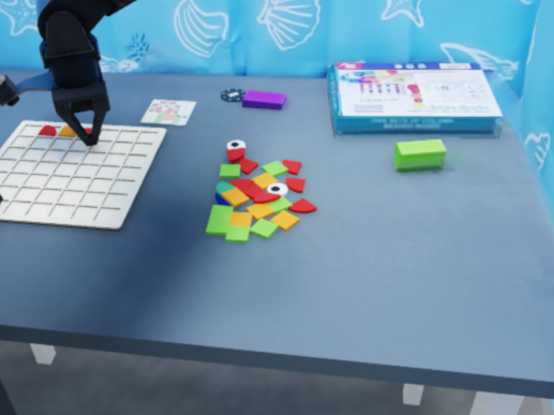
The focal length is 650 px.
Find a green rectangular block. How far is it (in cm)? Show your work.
Pixel: (421, 158)
Edge pixels: (393, 158), (445, 154)
Apparent size = sqrt((445 - 393)^2 + (158 - 154)^2) = 52 px
Real size: about 6.4 cm
Depth = focal length * real size / apparent size = 650 * 6.4 / 52 = 80.0 cm
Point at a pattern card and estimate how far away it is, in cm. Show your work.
Pixel: (156, 113)
Edge pixels: (146, 111), (190, 113)
Apparent size = sqrt((190 - 146)^2 + (113 - 111)^2) = 44 px
Real size: about 6.6 cm
Depth = focal length * real size / apparent size = 650 * 6.6 / 44 = 97.5 cm
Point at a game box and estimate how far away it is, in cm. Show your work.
Pixel: (413, 102)
Edge pixels: (330, 100), (496, 100)
Apparent size = 496 - 330 = 166 px
Real size: about 23.2 cm
Depth = focal length * real size / apparent size = 650 * 23.2 / 166 = 90.8 cm
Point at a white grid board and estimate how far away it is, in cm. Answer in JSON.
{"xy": [118, 172], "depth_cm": 84.7}
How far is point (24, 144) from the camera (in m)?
0.911
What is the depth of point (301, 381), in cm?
148.8
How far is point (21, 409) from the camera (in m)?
1.456
